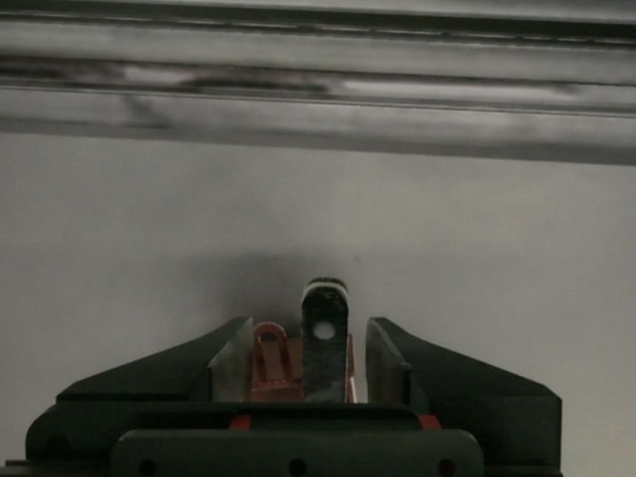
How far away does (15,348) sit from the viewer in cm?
23.0

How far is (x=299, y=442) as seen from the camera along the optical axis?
0.10 meters

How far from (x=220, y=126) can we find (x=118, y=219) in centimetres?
4.1

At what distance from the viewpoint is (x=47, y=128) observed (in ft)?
0.68

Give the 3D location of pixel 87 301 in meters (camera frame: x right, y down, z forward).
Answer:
(-0.072, 0.020, 0.223)

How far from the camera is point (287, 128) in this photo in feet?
0.70

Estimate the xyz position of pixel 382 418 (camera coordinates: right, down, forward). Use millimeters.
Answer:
(10, 27, 109)

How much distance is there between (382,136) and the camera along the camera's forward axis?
213 millimetres

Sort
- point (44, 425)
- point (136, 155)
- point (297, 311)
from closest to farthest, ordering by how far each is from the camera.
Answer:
point (44, 425) → point (136, 155) → point (297, 311)

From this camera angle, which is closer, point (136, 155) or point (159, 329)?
point (136, 155)

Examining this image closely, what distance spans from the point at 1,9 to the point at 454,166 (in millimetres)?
145

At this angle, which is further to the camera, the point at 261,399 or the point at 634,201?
the point at 261,399

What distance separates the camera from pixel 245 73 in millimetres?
215

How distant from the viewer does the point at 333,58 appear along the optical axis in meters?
0.20

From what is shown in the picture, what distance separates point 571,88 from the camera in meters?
0.22

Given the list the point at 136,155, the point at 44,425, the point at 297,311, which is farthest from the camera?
the point at 297,311

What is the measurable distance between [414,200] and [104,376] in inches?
4.39

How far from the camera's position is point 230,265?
0.22 m

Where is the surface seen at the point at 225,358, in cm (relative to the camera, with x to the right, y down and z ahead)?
(-1.9, 2.4, 14.6)

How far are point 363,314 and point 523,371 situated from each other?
2.22 inches

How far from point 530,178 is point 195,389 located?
125 mm

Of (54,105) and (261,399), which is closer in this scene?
(54,105)

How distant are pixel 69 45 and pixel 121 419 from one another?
0.13 metres
